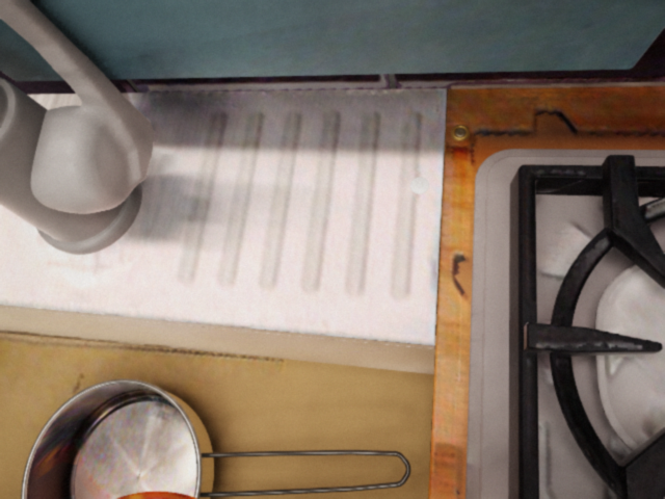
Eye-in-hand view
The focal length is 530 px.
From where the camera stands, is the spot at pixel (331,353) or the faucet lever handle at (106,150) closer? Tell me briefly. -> The faucet lever handle at (106,150) is the nearer one.
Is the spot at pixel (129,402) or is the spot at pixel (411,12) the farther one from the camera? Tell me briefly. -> the spot at pixel (129,402)
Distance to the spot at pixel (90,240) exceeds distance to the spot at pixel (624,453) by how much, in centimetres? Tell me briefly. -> By about 6.0 cm.
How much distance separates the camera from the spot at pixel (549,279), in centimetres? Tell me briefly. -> About 19.7 cm.
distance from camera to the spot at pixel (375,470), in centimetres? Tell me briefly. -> Close to 28.0 cm.
